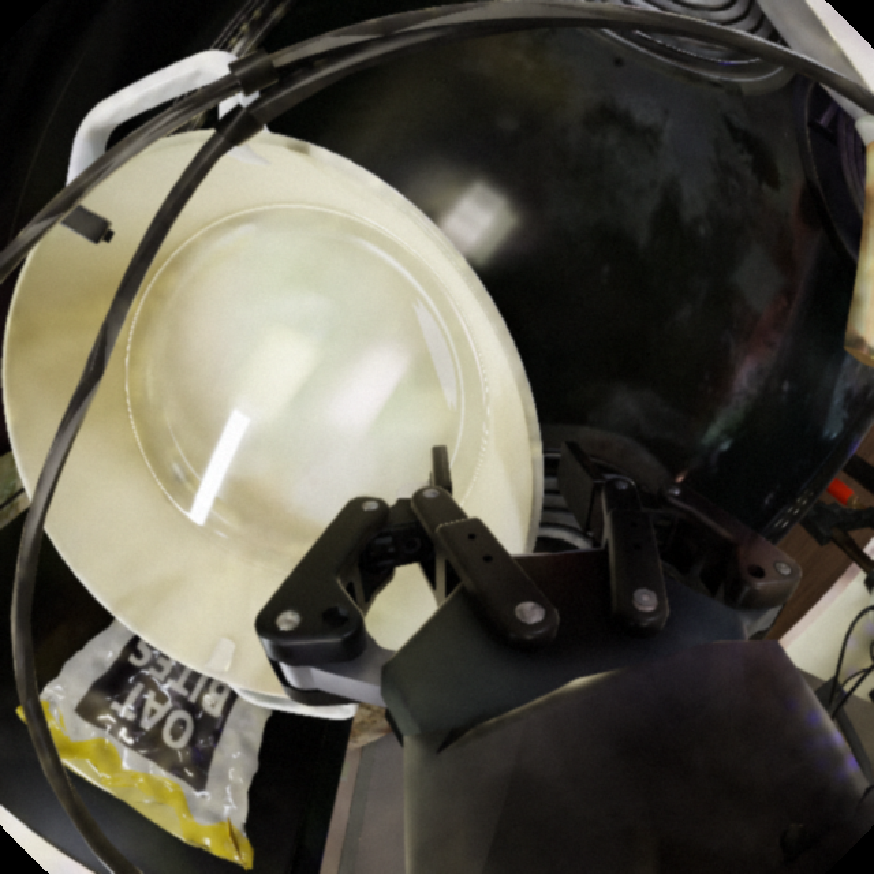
What is the forward (approach-axis) distance from the jaw tips to the point at x=291, y=11? Round it. Spell it out.
Three inches.
How far are the fingers' ends from the point at x=389, y=86? Round it. Spell it out.
Eight inches.
In the robot's wrist image, does the tool tip move up or down to aim at the point at x=210, y=579?
Down.
in my own camera frame should I move up or down so I'm pointing straight at the point at x=291, y=11
Up.
My fingers vs the point at x=210, y=579: how far apart, left to right? Round it. Spell it out.
Seven inches to the left.
Looking at the gripper, is the point at x=291, y=11 off to its left or its right?
Left.
